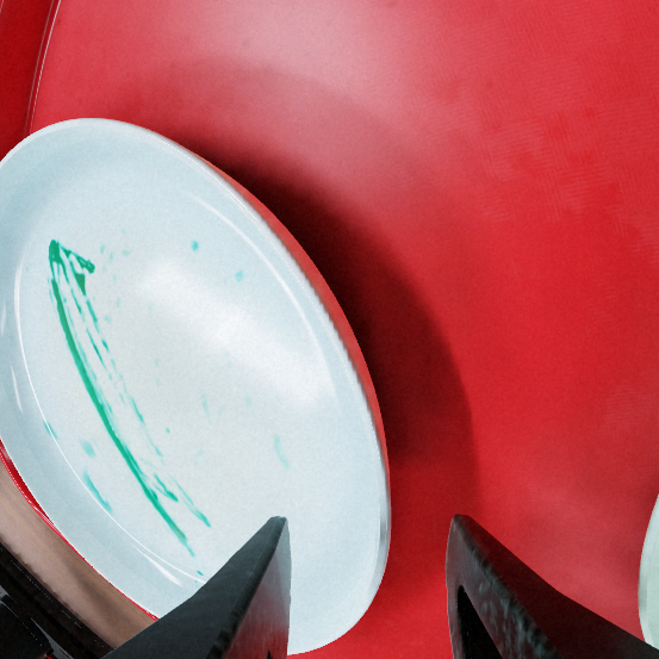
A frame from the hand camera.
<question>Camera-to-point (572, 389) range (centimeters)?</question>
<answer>About 9.2 cm.</answer>
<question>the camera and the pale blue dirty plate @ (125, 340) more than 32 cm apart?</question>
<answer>No.</answer>
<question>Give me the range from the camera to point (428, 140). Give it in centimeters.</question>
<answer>About 9.0 cm.</answer>
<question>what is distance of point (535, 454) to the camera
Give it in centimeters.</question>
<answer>About 10.0 cm.</answer>
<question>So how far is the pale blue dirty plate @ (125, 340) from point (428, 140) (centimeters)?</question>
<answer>About 10.5 cm.</answer>
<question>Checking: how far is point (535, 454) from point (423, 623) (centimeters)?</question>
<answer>About 7.8 cm.</answer>
